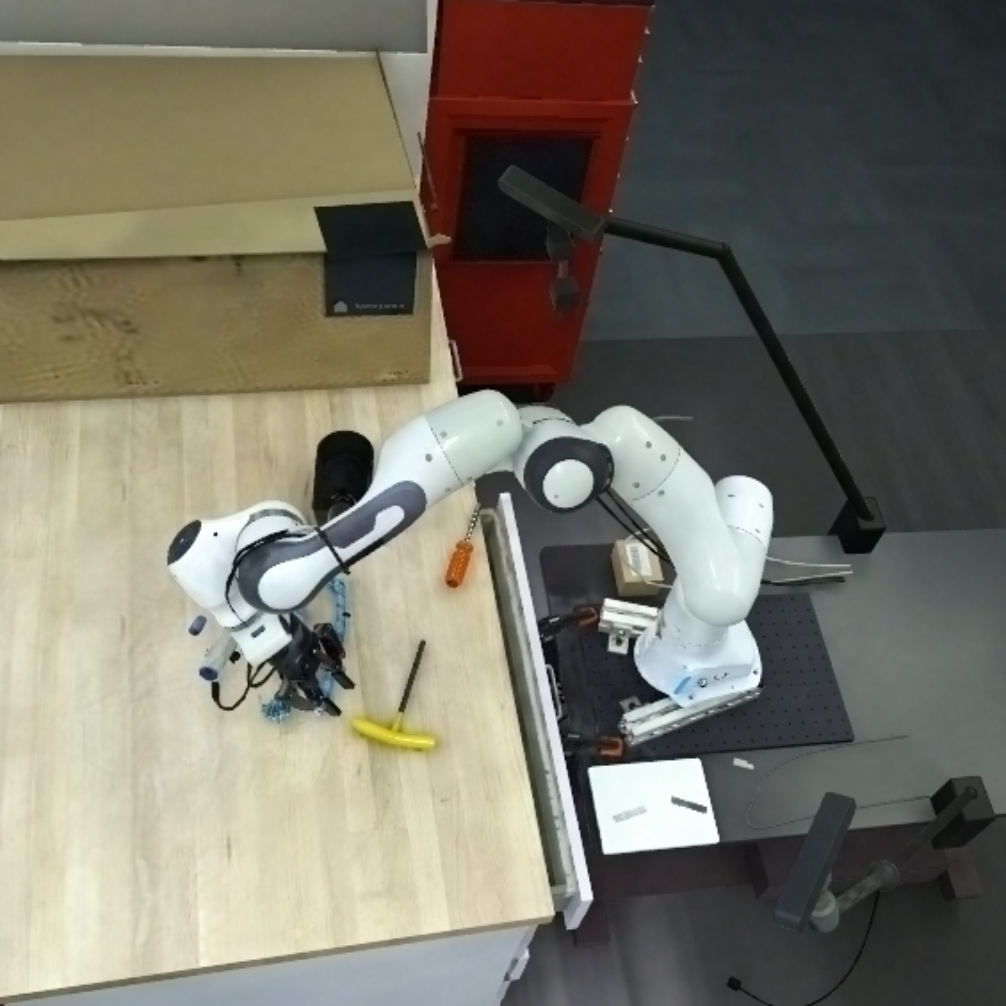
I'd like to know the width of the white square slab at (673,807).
About 0.20 m.
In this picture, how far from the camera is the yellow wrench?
About 1.81 m.
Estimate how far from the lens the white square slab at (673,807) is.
About 1.97 m.
